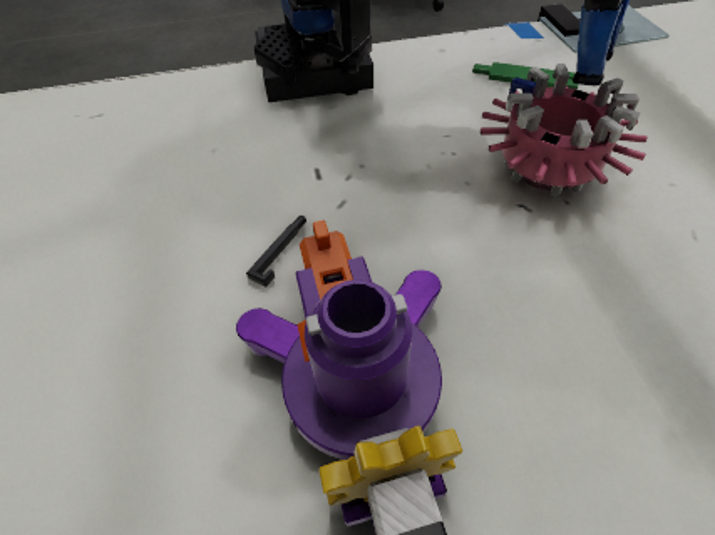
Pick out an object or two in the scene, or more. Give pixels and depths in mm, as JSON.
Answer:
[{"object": "orange slotted bar", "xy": [315, 256], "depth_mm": 278}, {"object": "black rod", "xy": [267, 259], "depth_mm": 303}, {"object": "pinion", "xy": [431, 457], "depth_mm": 181}]

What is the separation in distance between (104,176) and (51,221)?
0.055 metres

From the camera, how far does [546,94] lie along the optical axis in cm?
33.7

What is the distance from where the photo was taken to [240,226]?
332mm

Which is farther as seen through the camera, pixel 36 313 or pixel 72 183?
pixel 72 183

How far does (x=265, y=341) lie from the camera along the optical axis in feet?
0.802

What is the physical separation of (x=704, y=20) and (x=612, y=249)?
37.5cm

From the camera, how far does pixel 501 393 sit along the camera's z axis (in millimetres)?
248

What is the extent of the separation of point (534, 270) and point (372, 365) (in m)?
0.164

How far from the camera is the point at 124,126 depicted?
41.5 cm

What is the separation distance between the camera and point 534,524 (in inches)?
8.26

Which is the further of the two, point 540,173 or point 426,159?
point 426,159

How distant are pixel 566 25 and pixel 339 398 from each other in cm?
47.2

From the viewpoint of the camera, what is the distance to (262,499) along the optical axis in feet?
0.725

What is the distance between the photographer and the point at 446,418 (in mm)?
241

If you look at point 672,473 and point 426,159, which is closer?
point 672,473

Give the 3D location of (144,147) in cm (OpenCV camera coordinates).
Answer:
(-18.1, -10.2, 39.4)

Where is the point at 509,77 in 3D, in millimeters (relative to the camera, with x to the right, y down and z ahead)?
(142, -177, 429)
